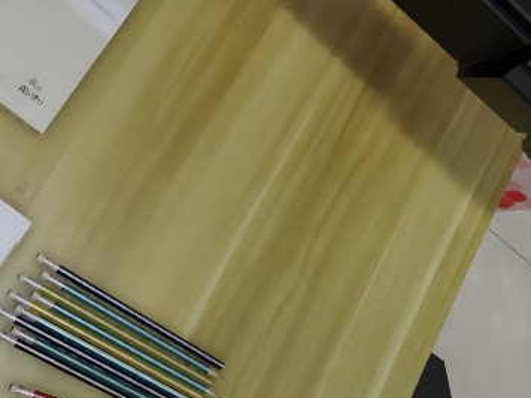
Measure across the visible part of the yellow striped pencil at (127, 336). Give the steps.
Actual size ≈ 19.0 cm
Endpoints: (18, 275), (211, 383)
Size in pixels = √((211 − 18)² + (383 − 275)²) = 221 px
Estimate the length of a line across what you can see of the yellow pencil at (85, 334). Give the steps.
Actual size ≈ 18.8 cm
Endpoints: (7, 292), (201, 397)
Size in pixels = √((201 − 7)² + (397 − 292)²) = 221 px
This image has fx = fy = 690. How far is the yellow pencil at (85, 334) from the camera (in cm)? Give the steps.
Depth = focal length × actual size ÷ size in pixels = 690 × 18.8 ÷ 221 = 58.7 cm
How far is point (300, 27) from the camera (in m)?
0.646
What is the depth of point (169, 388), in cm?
57.8
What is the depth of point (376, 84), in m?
0.680
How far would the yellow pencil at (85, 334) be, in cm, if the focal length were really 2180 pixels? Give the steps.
Depth = focal length × actual size ÷ size in pixels = 2180 × 18.8 ÷ 221 = 185.4 cm
